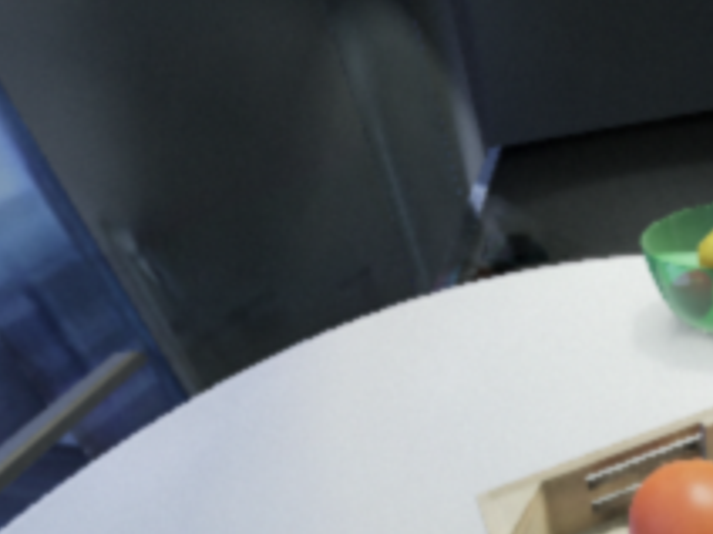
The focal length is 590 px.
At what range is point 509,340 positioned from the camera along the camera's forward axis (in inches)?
21.71

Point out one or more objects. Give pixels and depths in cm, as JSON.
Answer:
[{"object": "green bowl", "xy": [711, 293], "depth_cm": 39.7}]

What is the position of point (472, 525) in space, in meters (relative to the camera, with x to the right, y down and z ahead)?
(0.072, 0.165, 0.354)

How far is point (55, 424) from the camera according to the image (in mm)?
1074

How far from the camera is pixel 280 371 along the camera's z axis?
64.9cm

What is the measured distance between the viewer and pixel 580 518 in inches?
12.10

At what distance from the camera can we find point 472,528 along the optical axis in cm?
35.1

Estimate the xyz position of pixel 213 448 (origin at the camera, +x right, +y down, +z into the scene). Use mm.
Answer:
(-111, 159, 552)

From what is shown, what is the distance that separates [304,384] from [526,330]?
22.1cm

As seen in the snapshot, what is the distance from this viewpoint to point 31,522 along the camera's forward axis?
1.775 ft

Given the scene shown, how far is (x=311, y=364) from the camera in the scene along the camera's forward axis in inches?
25.26

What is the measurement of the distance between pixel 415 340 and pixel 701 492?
0.40 metres

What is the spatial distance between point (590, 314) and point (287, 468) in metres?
0.31

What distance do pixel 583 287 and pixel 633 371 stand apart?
0.593 feet

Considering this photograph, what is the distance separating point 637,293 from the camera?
552 mm
